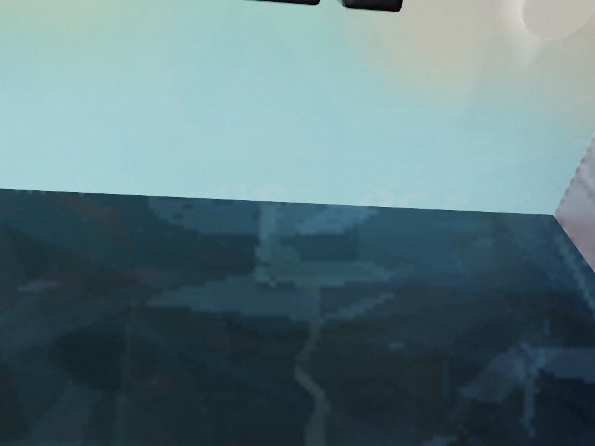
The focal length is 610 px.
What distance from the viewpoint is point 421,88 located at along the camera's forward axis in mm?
207

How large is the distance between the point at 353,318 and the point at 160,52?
0.334ft

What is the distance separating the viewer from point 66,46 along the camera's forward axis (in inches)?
7.32

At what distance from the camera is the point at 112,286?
0.597 feet

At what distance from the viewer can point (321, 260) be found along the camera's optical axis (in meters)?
0.205

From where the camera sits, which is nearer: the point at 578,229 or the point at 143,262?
the point at 143,262

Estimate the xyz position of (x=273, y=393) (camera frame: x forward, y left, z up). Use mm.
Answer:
(158, 6, -45)

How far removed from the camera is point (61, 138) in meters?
0.205

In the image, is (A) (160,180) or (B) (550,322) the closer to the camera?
(B) (550,322)

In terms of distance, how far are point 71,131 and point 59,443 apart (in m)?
0.107

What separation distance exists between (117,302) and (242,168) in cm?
6.9

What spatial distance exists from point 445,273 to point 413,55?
7.3cm

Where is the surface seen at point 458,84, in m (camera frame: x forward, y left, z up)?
(0.207, -0.054, 0.047)

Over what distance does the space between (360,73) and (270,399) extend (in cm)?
10.8

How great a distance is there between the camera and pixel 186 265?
0.636ft

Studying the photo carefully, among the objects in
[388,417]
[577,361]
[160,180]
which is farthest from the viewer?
[160,180]

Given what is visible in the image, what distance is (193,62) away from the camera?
19.3 cm

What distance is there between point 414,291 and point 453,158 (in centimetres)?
5.7

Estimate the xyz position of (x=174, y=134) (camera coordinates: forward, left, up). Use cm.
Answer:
(20.8, 4.2, 3.0)

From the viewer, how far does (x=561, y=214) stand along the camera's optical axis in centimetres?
24.1

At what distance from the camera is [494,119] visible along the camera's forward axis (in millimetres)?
217

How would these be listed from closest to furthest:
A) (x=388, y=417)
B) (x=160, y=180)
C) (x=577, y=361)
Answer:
(x=388, y=417) < (x=577, y=361) < (x=160, y=180)

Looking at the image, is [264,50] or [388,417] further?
[264,50]
